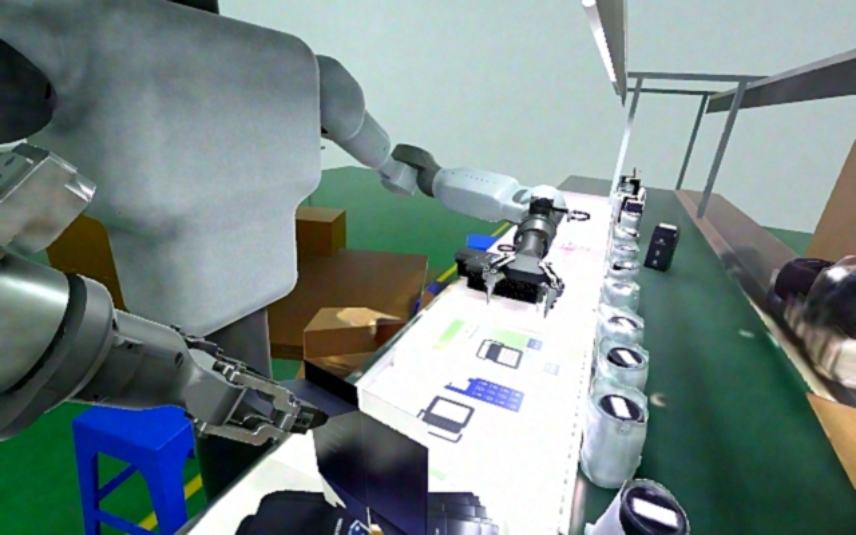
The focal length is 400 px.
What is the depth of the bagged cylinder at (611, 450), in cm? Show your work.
Real size ≈ 15.3 cm
Opposite edges: (607, 488), (619, 384)
Size in the image = sqrt((619 - 607)^2 + (488 - 384)^2) = 105 px
Distance = focal length * real size / size in the image = 400 * 15.3 / 105 = 58.3 cm
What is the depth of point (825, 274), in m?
0.962
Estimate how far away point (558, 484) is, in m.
0.582
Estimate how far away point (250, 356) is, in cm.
61.3
